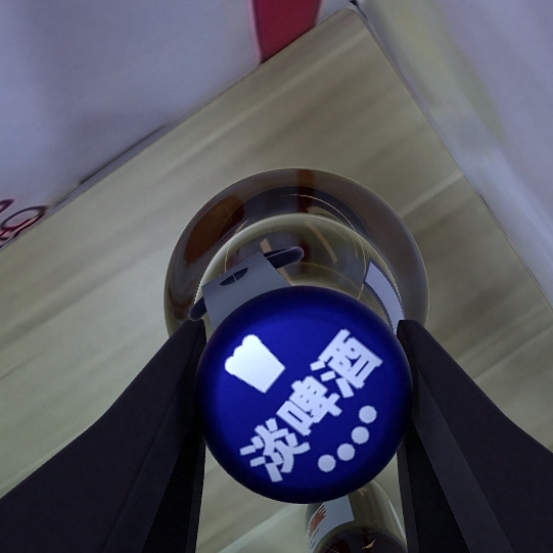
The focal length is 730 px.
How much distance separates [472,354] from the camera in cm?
57.9

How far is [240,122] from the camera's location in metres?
0.568

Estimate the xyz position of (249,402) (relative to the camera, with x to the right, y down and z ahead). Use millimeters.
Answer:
(-3, 16, 91)

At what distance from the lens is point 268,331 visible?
90 millimetres

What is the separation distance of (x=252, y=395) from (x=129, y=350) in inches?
19.80

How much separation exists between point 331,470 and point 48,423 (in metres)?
0.533

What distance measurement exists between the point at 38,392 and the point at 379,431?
534 mm

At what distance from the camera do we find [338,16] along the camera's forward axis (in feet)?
1.846

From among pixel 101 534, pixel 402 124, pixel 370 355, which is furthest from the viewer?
pixel 402 124

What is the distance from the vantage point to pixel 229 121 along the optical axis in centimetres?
56.8

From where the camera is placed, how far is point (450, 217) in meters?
0.572

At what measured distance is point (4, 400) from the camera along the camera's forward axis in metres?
0.582

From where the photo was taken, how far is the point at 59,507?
68 mm

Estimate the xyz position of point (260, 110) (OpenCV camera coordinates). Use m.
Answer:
(-0.013, -0.129, 0.567)

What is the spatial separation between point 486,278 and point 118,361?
298 millimetres

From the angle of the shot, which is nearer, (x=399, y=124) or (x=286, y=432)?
(x=286, y=432)

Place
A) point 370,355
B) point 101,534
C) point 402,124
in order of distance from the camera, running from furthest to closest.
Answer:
point 402,124 > point 370,355 > point 101,534

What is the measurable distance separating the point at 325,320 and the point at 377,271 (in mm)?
47

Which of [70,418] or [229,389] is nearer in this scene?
[229,389]

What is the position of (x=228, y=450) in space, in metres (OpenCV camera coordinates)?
(-0.006, 0.022, 0.092)

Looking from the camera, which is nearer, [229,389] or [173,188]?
[229,389]

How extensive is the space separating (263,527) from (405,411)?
53.0 cm

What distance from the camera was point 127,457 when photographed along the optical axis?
76mm
